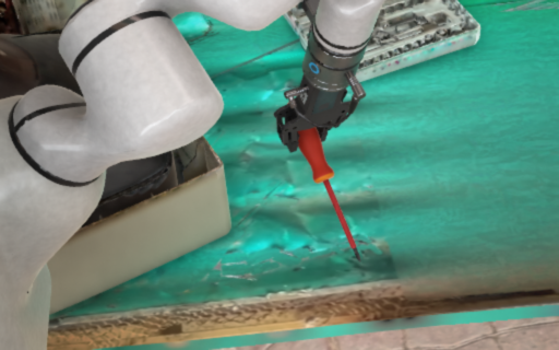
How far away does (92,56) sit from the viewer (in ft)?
2.35

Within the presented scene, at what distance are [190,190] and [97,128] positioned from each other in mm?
472

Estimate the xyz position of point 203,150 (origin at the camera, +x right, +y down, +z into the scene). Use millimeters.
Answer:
(-92, -30, 1276)

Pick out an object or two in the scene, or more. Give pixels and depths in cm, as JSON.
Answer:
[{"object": "red screwdriver", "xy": [307, 140], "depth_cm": 119.4}]

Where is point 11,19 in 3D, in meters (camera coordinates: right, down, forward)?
(-0.363, -0.211, 1.424)

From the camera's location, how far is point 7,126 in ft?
2.53

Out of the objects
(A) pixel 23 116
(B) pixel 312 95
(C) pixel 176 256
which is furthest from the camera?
(C) pixel 176 256

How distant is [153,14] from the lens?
0.73 meters

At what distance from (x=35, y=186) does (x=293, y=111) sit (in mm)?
440

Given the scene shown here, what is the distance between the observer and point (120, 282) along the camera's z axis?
1.26 m

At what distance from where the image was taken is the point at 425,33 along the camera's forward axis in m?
1.51

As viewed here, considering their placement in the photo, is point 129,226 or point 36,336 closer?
point 36,336

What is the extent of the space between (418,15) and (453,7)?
0.06 m

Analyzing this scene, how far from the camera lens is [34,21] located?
1461 millimetres

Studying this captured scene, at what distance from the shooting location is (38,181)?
76.7 cm

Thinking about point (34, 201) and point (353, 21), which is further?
point (353, 21)

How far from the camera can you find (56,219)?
0.79 m

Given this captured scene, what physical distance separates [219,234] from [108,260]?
14.9cm
